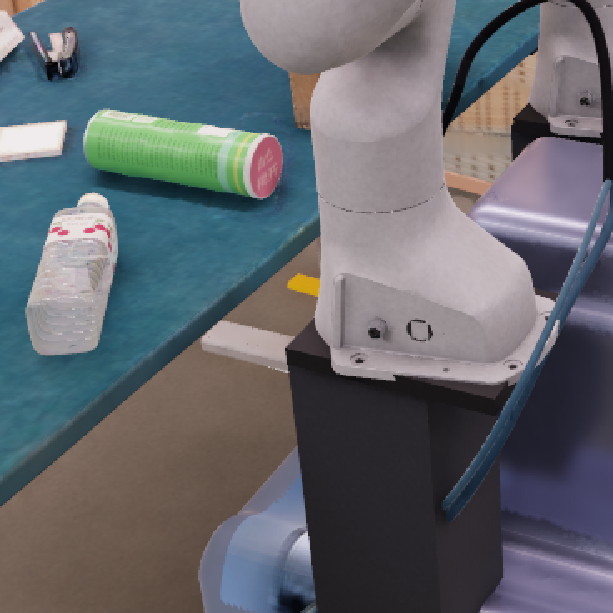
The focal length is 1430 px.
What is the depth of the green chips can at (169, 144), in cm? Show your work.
Real span ≈ 6.5 cm
Edge pixels: (164, 179), (174, 120)
Span in the image = √((174 − 164)² + (179 − 120)²) = 60 px
Depth = focal length × real span ÷ span in the image = 1430 × 6.5 ÷ 60 = 154.9 cm
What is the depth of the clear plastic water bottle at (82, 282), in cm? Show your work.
Real span ≈ 6.9 cm
Edge pixels: (36, 272), (109, 288)
Span in the image = √((109 − 36)² + (288 − 272)²) = 75 px
Depth = focal length × real span ÷ span in the image = 1430 × 6.9 ÷ 75 = 131.6 cm
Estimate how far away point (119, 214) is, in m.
1.511
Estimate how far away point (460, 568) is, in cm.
138.0
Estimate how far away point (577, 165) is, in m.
1.519
